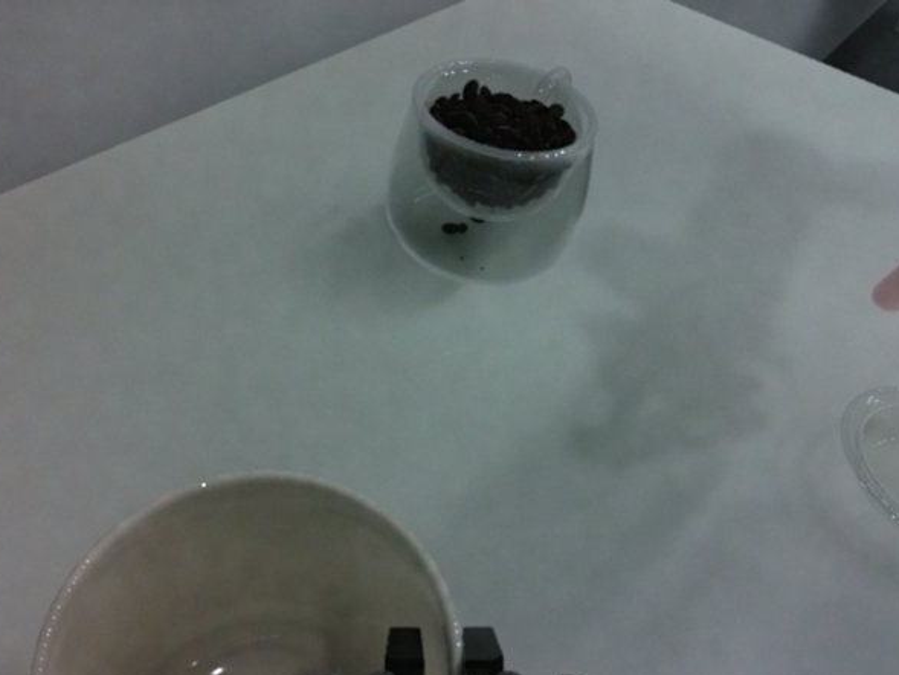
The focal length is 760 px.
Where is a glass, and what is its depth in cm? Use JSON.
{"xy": [538, 209], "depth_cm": 35.7}
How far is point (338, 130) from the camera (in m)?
0.484
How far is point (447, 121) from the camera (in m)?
0.374
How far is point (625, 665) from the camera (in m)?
0.273
